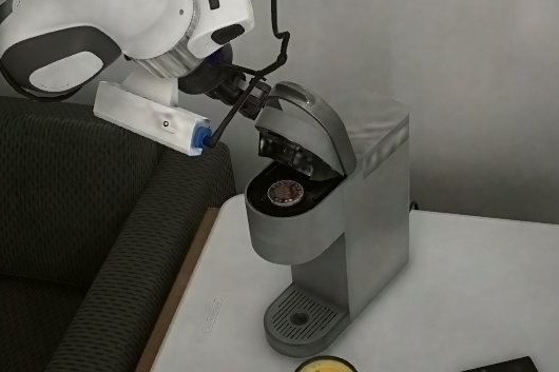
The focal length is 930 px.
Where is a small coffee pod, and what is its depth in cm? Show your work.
Position in the image: (283, 194)
Opposite edges: (268, 193), (302, 193)
Size in pixels = 302 - 268 = 34 px
True size: about 4.5 cm
Depth = focal length * true size / size in pixels = 930 * 4.5 / 34 = 123.1 cm
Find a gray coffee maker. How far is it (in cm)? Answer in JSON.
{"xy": [368, 223], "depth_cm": 131.0}
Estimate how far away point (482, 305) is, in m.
1.392
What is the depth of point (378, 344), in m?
1.352
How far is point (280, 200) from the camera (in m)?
1.196
